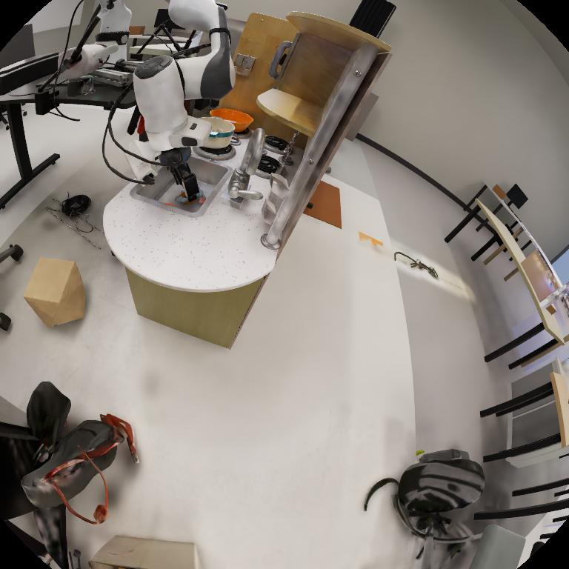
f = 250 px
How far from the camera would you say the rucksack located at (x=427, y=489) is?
64.3 cm
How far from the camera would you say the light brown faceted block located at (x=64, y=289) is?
62.9 cm
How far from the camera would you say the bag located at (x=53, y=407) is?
41.6 cm
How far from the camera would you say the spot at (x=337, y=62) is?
41.8 cm
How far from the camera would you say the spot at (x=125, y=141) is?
146.4 cm
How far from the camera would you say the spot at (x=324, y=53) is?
40.5 cm
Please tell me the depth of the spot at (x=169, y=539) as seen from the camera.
45.1 cm
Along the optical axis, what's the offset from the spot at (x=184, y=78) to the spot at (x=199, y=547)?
12.9 cm
